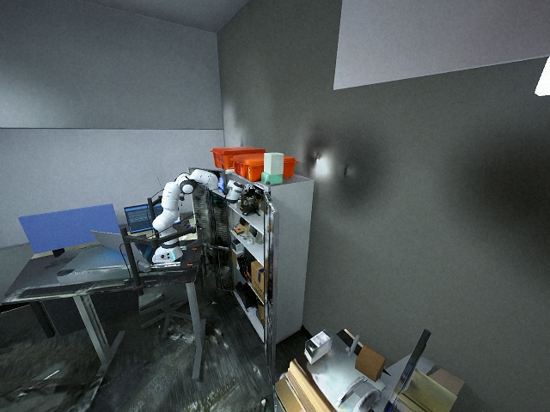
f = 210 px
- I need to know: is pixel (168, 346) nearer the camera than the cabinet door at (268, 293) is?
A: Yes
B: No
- B
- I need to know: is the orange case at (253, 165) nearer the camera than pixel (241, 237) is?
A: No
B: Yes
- B
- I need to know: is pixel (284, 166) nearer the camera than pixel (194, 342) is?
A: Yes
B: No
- A
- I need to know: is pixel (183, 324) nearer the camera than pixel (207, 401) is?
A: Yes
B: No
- B
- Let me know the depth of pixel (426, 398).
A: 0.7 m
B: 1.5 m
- A
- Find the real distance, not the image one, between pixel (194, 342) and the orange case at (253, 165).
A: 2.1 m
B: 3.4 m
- A
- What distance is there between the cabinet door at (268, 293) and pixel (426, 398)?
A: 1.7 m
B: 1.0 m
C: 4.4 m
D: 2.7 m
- B
